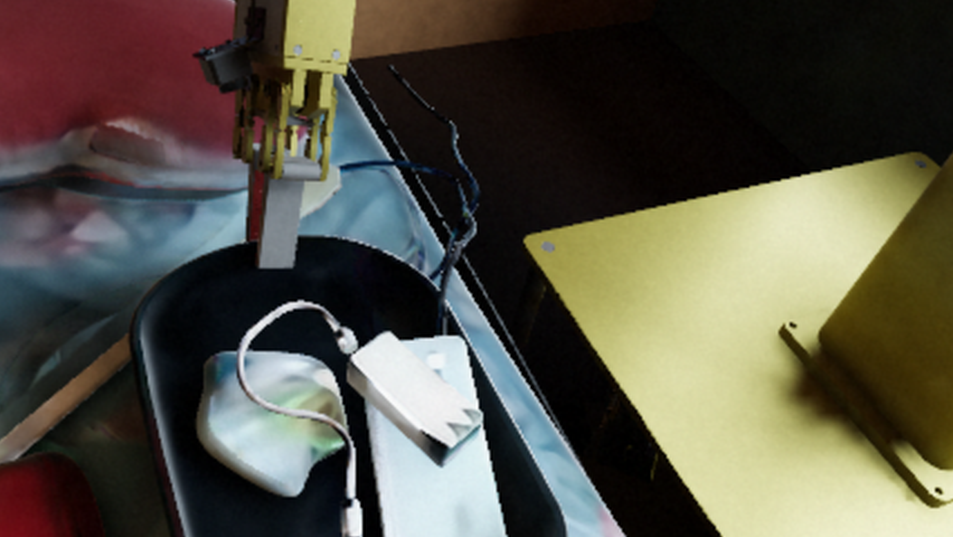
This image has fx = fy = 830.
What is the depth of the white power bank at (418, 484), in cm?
44.0
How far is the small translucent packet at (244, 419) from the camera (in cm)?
45.8
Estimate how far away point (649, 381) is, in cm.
65.6
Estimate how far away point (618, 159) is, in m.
1.326
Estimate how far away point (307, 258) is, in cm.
54.4
